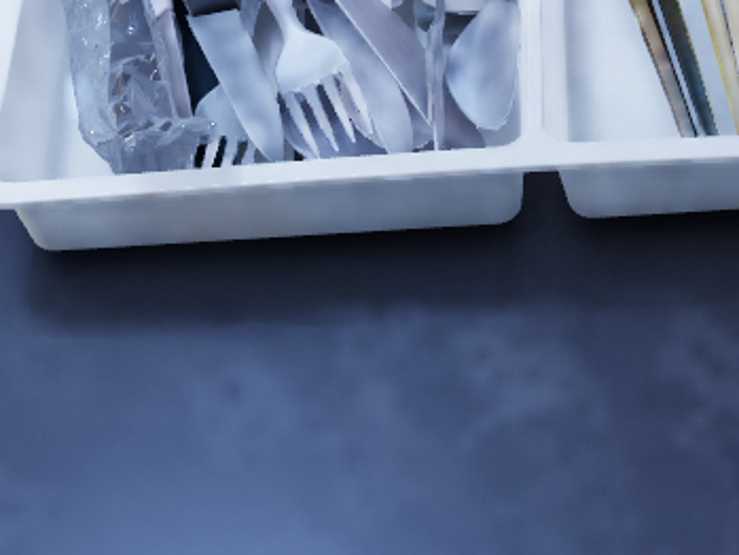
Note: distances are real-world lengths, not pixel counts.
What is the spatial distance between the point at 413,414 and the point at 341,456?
0.03 metres

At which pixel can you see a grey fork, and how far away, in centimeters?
(299, 58), 78.4 centimeters

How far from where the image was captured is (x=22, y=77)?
78.9 centimetres

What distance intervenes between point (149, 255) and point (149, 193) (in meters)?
0.05

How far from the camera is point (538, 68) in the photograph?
737mm

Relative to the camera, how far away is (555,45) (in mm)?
778

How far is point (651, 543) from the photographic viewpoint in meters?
0.67

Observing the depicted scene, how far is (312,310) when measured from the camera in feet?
2.45

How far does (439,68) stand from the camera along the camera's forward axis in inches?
30.39

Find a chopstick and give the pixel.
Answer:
[737,15]

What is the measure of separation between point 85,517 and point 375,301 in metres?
0.12

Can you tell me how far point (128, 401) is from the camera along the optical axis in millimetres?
734

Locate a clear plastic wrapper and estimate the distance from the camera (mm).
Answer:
(111, 106), 762 mm

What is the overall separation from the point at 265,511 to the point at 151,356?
7.7 cm

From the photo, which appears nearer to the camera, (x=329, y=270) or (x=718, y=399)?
(x=718, y=399)

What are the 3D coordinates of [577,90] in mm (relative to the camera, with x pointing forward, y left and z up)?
(791, -74, 66)

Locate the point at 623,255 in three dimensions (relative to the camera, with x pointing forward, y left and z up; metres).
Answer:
(0.744, -0.085, 0.007)

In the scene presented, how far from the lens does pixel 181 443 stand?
0.72m
